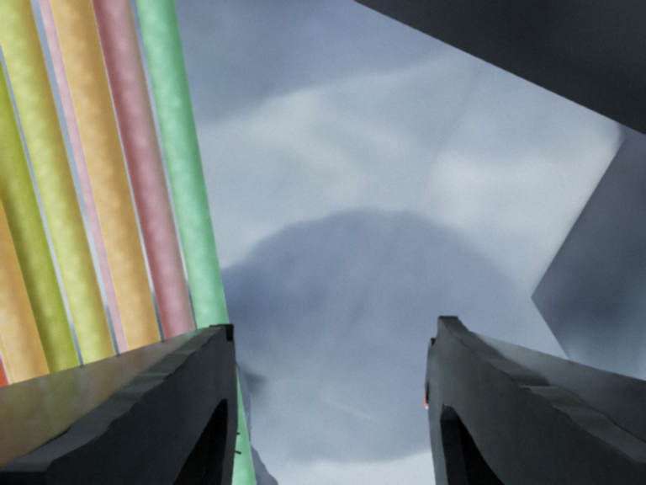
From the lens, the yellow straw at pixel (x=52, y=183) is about 0.121 metres away.
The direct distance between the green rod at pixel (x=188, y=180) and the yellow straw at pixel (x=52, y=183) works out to 0.023 metres.
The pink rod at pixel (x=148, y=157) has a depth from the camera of 0.119 metres.
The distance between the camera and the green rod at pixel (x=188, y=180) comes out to 0.120 metres.
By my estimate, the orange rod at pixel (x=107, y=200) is 0.116 metres from the camera.
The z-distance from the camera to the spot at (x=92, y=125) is 0.112 metres.
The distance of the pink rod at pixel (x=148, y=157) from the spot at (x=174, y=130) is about 0.007 metres.
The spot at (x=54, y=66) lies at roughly 0.115 metres from the camera.
